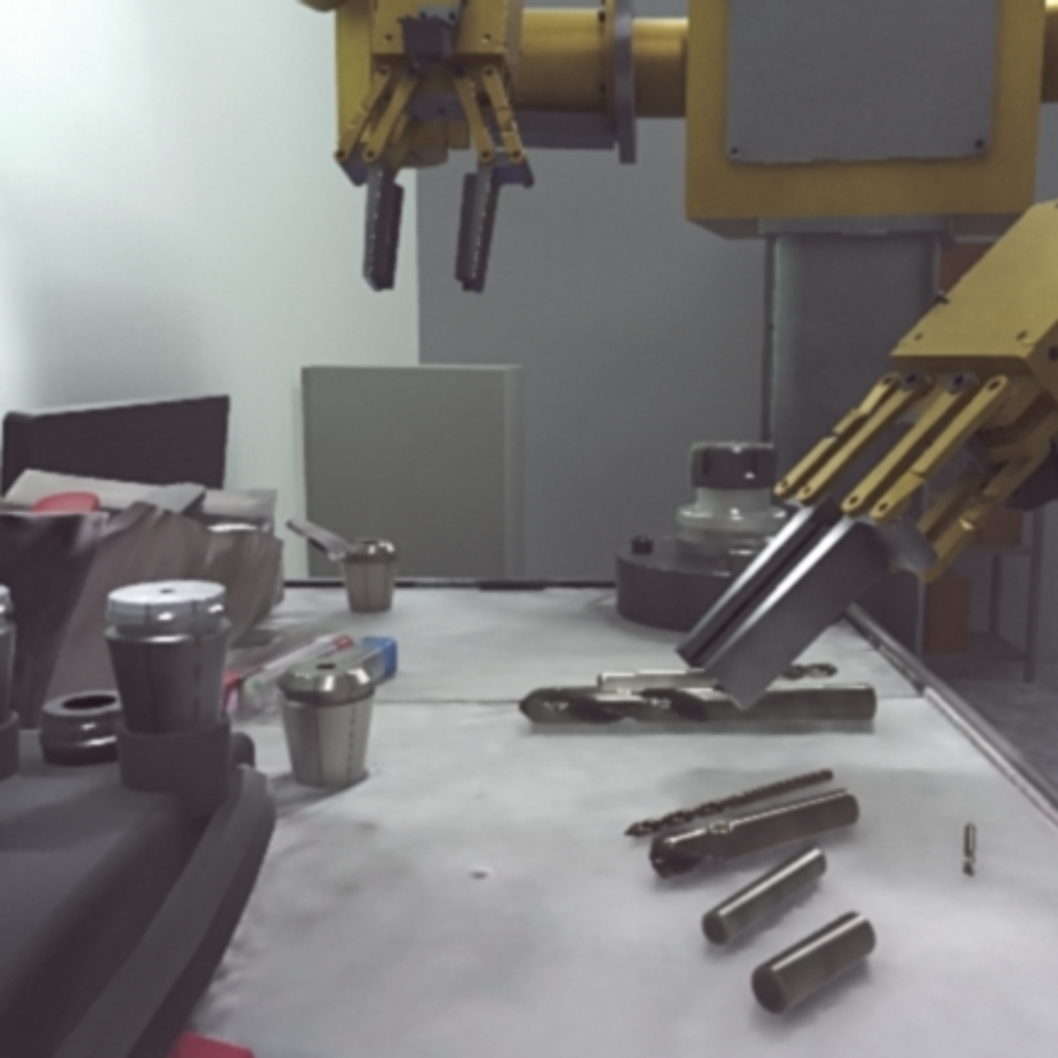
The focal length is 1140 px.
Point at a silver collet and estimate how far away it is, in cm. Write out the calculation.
Pixel: (329, 735)
Edge pixels: (325, 659), (325, 787)
Span in the image = 787 - 659 = 128 px
True span ≈ 4.2 cm
Depth = focal length × true span / span in the image = 1140 × 4.2 / 128 = 37.4 cm
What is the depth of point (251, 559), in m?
0.509
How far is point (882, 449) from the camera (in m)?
1.034
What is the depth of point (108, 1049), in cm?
18.8
